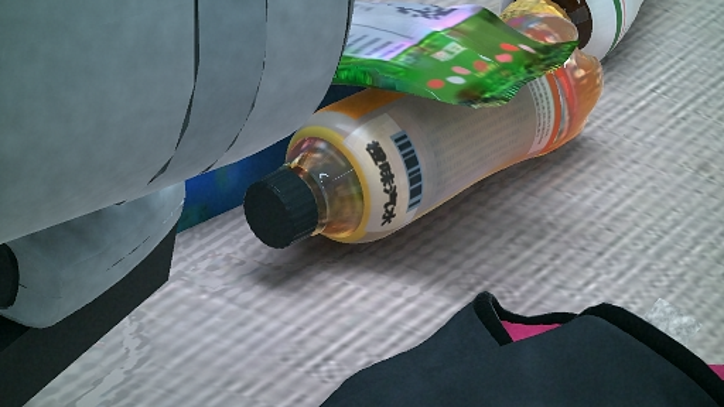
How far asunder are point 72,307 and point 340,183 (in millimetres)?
376

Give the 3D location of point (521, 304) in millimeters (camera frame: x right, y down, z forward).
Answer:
(67, 43, 847)

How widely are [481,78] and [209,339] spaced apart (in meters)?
0.160

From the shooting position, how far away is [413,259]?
0.881 m

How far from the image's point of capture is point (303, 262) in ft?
2.882

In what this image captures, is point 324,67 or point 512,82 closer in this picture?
point 324,67

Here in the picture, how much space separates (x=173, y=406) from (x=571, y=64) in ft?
0.901

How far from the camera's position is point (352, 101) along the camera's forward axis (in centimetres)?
87.8

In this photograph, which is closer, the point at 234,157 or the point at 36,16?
the point at 36,16

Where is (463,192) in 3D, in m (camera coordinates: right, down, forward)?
(0.047, -0.005, 0.936)

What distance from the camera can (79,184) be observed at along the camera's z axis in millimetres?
393

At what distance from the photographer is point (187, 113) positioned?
1.329 ft

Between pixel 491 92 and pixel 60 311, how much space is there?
0.390 metres

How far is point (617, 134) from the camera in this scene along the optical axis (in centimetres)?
99.1

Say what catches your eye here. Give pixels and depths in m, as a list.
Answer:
- green snack bag (456, 64): 0.861 m

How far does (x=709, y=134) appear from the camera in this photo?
3.251 feet

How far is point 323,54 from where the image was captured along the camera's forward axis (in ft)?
1.401

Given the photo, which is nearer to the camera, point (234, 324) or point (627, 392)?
point (627, 392)
